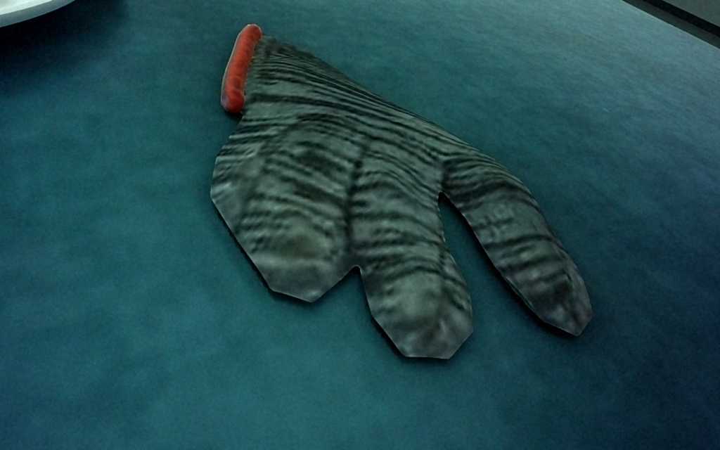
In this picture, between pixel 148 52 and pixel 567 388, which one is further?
pixel 148 52

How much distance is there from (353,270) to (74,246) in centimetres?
6.5

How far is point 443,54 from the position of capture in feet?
0.83

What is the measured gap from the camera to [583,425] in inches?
4.01

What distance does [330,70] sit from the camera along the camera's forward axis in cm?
19.1

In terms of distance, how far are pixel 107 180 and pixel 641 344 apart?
0.15m

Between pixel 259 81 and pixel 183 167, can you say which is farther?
pixel 259 81

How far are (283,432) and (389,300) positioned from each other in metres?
0.04

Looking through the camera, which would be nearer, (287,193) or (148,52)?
(287,193)

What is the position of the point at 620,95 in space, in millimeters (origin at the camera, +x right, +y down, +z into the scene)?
(158, -79, 277)

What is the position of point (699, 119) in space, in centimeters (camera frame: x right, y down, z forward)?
(21.0, -6.5, 28.1)

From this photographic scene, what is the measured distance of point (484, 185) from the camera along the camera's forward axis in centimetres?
14.7

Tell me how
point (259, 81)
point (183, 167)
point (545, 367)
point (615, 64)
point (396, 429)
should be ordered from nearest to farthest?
point (396, 429) < point (545, 367) < point (183, 167) < point (259, 81) < point (615, 64)

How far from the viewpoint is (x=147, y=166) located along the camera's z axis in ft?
0.42

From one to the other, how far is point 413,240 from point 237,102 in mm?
78

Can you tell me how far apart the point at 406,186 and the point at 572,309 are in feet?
0.18

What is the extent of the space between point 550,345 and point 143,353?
0.10 meters

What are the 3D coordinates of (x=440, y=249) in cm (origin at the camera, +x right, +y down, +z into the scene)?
(2.2, 0.7, 12.7)

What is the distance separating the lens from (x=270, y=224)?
0.363ft

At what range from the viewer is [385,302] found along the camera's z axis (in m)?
0.11

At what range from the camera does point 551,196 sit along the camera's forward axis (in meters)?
0.17

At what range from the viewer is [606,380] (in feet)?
0.37

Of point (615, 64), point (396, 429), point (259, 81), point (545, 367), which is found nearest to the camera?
point (396, 429)
